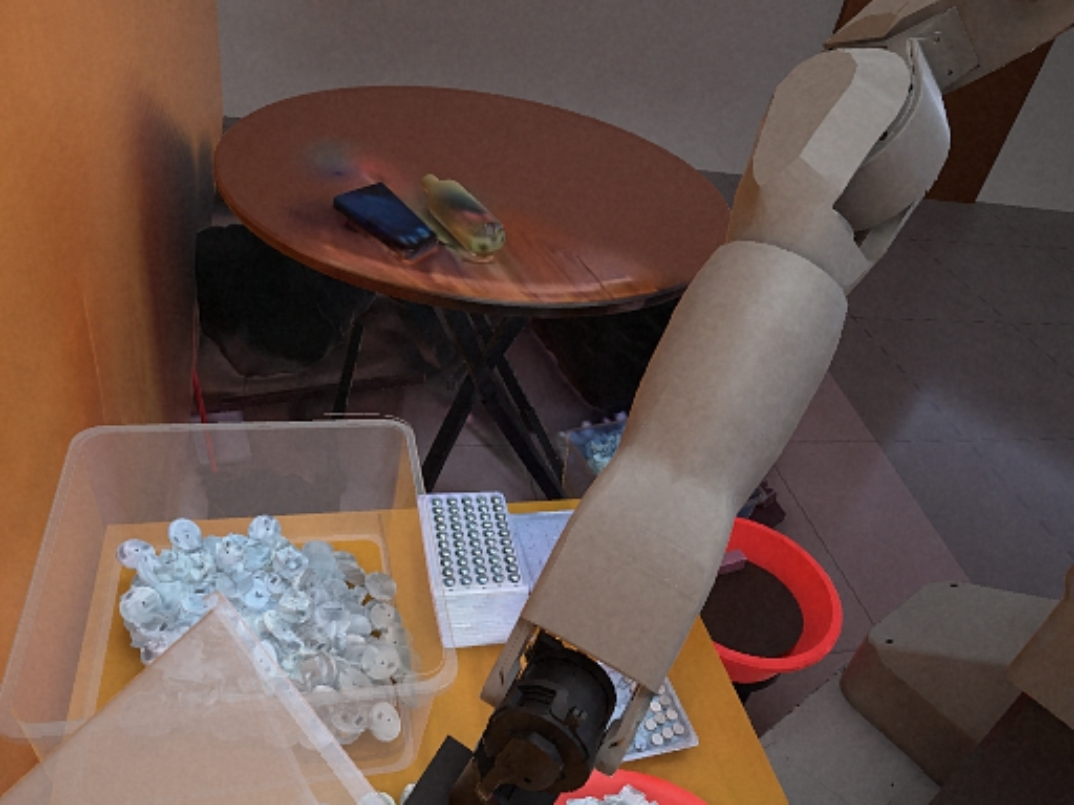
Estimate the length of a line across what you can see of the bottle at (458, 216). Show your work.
Actual size ≈ 4.9 cm
Edge pixels: (446, 228), (476, 199)
Size in pixels = sqrt((476 - 446)^2 + (228 - 199)^2) = 42 px
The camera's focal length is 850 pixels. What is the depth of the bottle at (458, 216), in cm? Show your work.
Distance from the camera = focal length * actual size / size in pixels = 850 * 4.9 / 42 = 99.2 cm
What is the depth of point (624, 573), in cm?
49.1
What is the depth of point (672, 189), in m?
1.284
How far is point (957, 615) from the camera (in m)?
1.143
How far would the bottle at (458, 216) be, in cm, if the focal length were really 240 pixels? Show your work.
Distance from the camera = focal length * actual size / size in pixels = 240 * 4.9 / 42 = 28.0 cm
